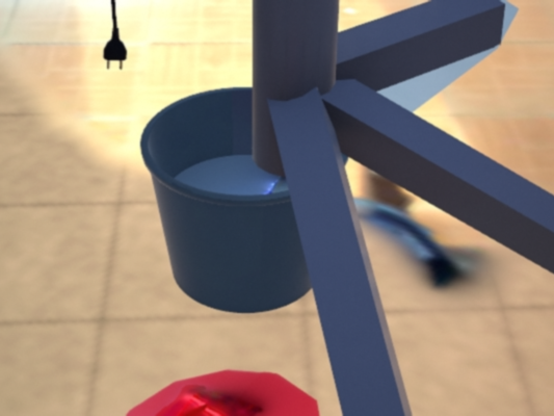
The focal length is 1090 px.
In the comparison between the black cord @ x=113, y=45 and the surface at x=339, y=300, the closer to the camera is the surface at x=339, y=300.
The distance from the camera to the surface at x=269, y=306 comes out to 1.60 m.
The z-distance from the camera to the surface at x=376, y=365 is 1.09 m.
